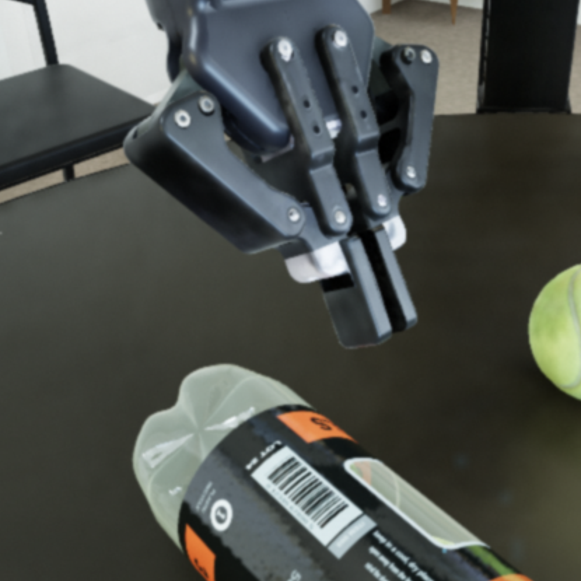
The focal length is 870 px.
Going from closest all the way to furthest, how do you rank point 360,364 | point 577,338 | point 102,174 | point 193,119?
1. point 193,119
2. point 577,338
3. point 360,364
4. point 102,174

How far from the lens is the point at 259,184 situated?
0.270 m

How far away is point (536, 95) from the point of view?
0.766m

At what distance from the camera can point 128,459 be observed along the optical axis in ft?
1.331

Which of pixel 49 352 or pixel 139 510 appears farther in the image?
pixel 49 352

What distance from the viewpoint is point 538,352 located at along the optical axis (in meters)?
0.409

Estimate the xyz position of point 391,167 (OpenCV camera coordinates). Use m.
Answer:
(0.036, -0.044, 0.310)

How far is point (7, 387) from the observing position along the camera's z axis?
45.4 cm

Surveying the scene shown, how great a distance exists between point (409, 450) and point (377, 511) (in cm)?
12.8

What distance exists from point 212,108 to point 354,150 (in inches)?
2.24

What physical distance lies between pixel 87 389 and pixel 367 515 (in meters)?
0.216

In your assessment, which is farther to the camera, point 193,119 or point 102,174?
point 102,174

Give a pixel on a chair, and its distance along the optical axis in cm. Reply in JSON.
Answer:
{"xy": [30, 143], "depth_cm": 147.9}

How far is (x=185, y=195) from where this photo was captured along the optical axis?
277 mm

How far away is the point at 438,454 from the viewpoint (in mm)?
400

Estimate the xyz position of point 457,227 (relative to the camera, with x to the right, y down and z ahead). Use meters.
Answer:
(0.108, -0.041, 0.567)

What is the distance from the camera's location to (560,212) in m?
0.577

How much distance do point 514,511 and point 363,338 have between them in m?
0.125
